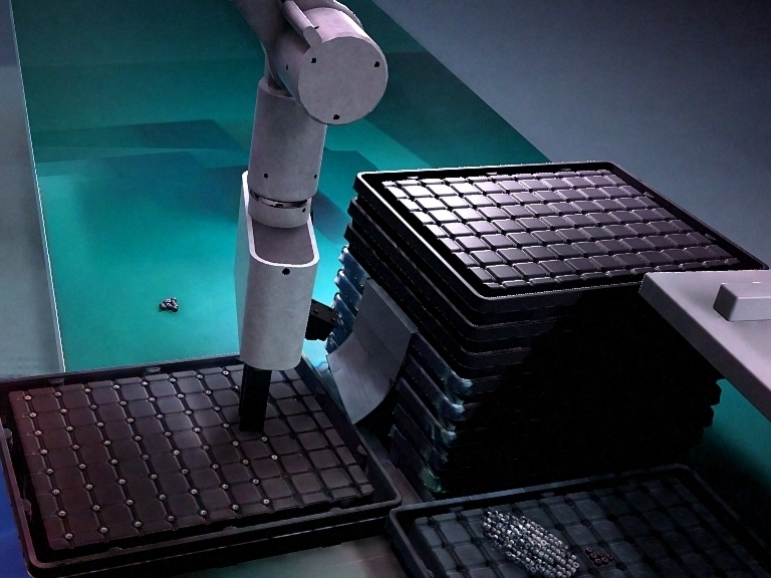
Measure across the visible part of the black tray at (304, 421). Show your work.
True span ≈ 28.9 cm
Edge pixels: (6, 487), (369, 445)
Span in the image = sqrt((369 - 6)^2 + (487 - 445)^2) = 365 px
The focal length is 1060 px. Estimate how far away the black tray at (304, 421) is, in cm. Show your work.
Depth = focal length * true span / span in the image = 1060 * 28.9 / 365 = 83.9 cm
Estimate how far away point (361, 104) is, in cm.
65.1
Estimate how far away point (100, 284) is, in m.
1.104
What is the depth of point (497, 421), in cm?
83.7
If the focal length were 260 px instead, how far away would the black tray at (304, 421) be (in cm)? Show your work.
Depth = focal length * true span / span in the image = 260 * 28.9 / 365 = 20.6 cm
